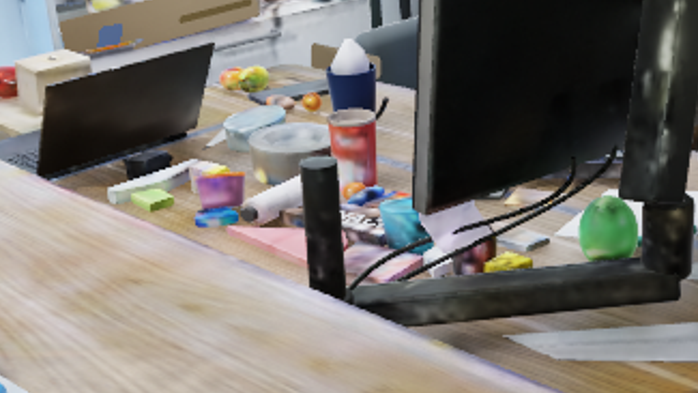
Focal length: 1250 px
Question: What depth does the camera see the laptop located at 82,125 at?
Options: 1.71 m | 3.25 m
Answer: 1.71 m

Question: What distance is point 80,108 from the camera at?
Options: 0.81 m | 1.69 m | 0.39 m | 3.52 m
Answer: 1.69 m

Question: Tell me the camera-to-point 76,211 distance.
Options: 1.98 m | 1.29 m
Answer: 1.29 m

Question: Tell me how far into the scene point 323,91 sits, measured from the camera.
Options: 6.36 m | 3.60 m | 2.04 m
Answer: 2.04 m

